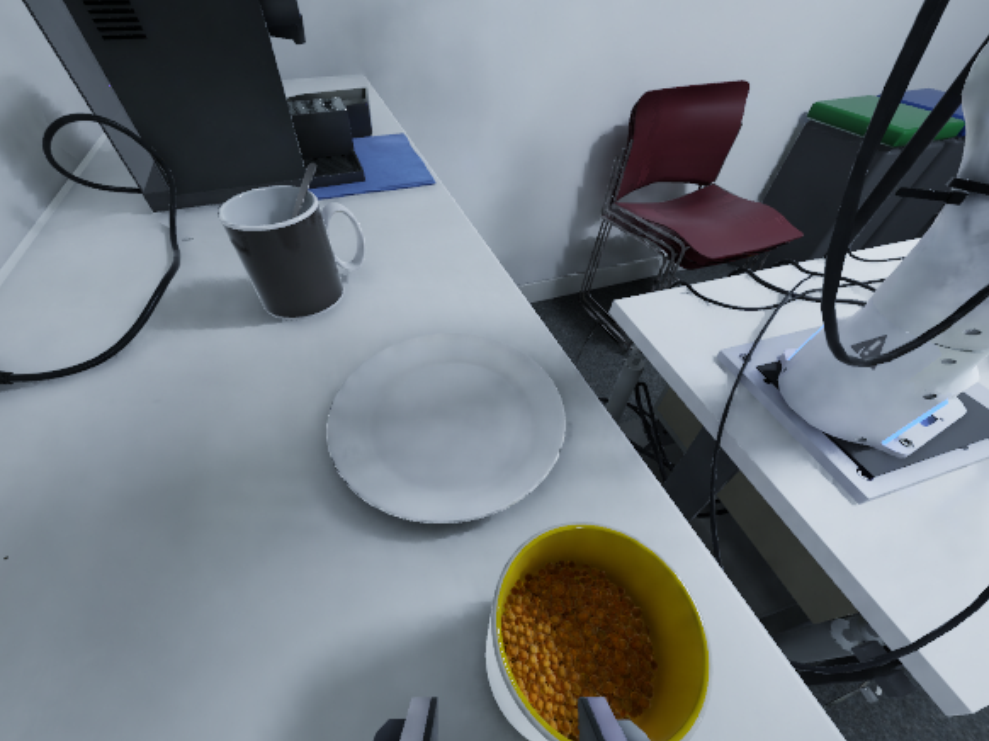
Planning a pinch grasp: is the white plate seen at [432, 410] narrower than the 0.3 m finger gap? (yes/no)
yes
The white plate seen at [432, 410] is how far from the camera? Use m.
0.332 m
